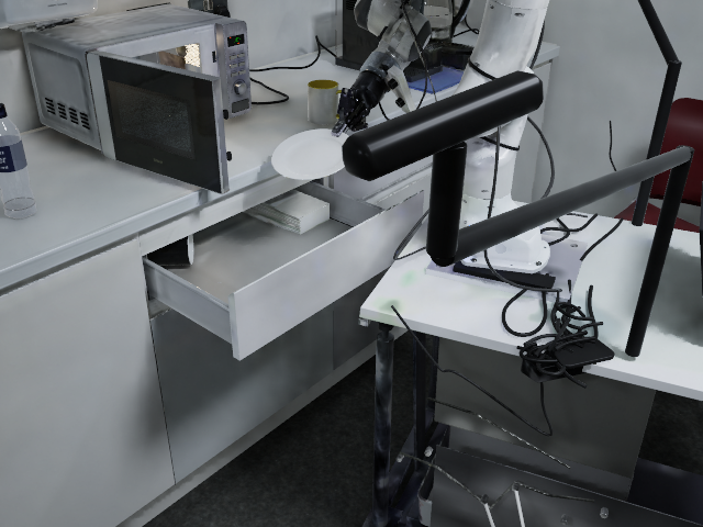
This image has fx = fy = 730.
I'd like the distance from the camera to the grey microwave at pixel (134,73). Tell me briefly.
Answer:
4.9 feet from the camera.
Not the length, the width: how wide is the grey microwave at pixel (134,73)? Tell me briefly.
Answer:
Probably around 1.8 feet.
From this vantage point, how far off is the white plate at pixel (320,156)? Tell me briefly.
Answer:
About 5.3 feet from the camera.
